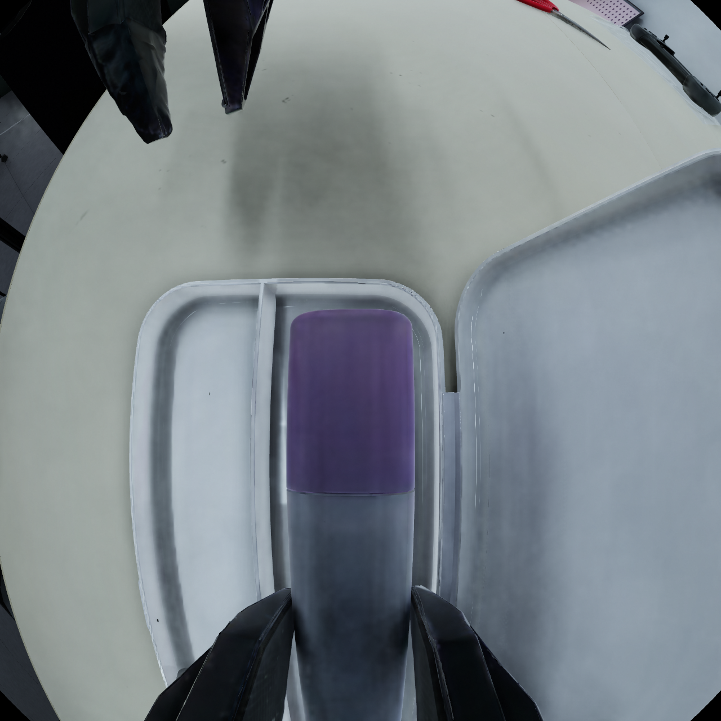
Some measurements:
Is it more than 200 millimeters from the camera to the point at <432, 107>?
No
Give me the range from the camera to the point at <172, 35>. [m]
Roughly 0.148 meters.
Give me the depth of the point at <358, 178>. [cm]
It's about 11.9 centimeters away.
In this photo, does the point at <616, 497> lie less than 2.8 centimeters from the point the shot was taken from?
No
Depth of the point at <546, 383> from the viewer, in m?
Around 0.067 meters.
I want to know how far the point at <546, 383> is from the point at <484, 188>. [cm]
About 9.6 centimeters.
